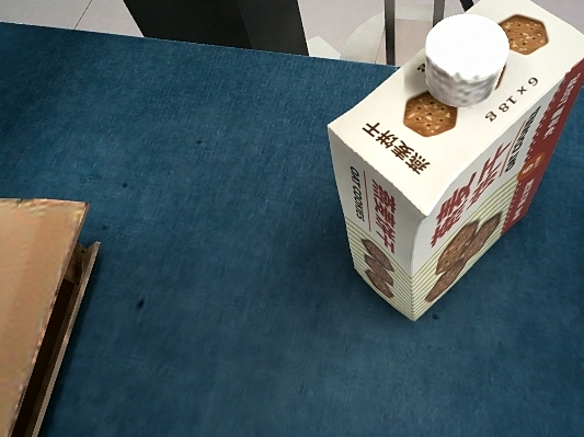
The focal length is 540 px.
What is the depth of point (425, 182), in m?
0.186
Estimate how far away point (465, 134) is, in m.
0.191
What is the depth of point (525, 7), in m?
0.214
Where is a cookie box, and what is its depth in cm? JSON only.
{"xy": [454, 163], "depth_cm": 18.7}
